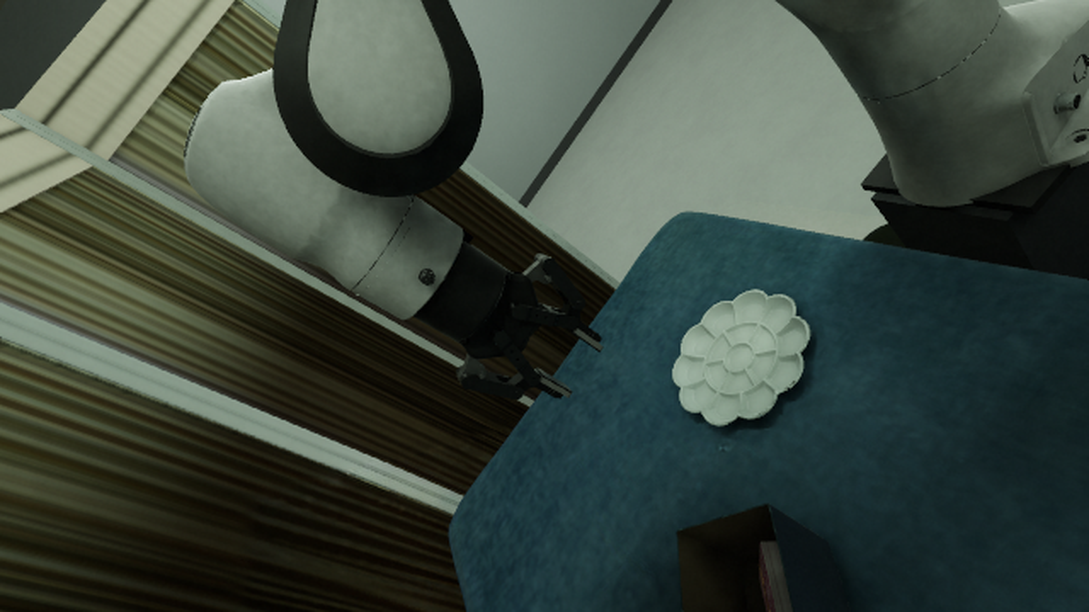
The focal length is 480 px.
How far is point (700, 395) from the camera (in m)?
0.60
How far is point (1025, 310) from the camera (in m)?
0.40
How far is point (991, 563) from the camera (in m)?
0.33
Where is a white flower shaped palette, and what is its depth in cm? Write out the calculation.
Position in the image: (734, 337)
Edges: (687, 411), (794, 304)
Apparent span = sqrt((794 - 687)**2 + (411 - 304)**2) = 151 px
True span ~ 17.6 cm
Depth = focal length * true span / apparent span = 480 * 17.6 / 151 = 55.9 cm
